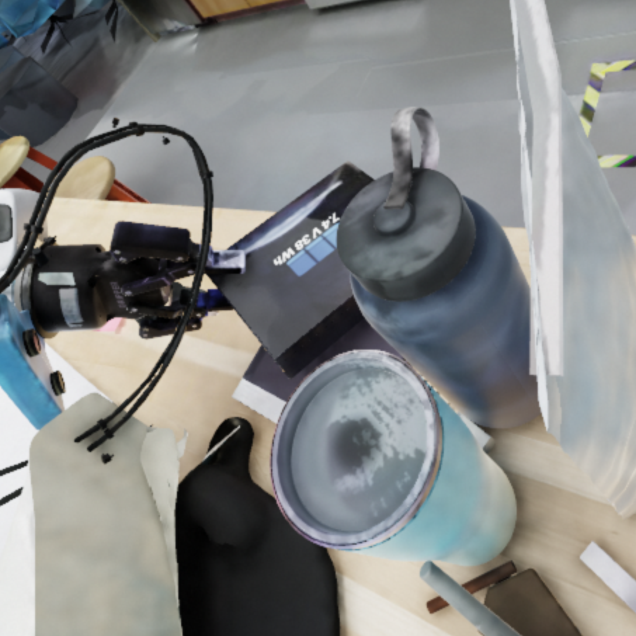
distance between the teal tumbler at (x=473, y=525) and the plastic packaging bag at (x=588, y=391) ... 13.6 centimetres
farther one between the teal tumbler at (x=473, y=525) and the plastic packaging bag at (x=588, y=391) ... the teal tumbler
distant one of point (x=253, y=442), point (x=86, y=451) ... point (x=253, y=442)
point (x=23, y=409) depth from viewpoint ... 43.1 centimetres
